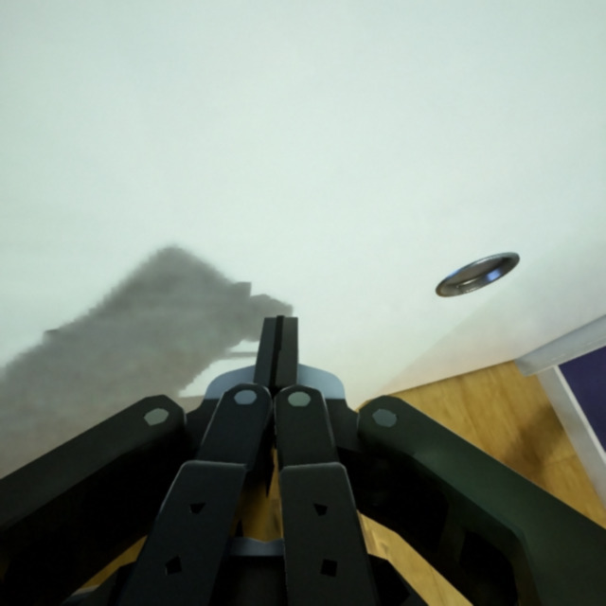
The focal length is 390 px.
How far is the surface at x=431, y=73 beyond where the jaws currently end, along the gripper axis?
21 mm ahead.

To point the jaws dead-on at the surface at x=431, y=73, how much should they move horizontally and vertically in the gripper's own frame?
Needs 45 mm to the right and 80 mm up to point at the surface at x=431, y=73.

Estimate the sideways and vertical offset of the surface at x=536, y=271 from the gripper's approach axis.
The in-plane displacement from the gripper axis to the surface at x=536, y=271 amounts to 283 mm to the right and 108 mm down.

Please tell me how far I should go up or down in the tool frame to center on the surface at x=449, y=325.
In the gripper frame, the vertical correction needed to align with the surface at x=449, y=325 is 137 mm down.

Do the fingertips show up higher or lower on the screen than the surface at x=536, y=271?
The fingertips are lower in the photo.

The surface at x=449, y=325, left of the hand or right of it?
Right, as far as I can tell.

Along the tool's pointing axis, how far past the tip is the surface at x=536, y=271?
Estimated 316 mm.

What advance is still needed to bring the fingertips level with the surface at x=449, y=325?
Approx. 240 mm.

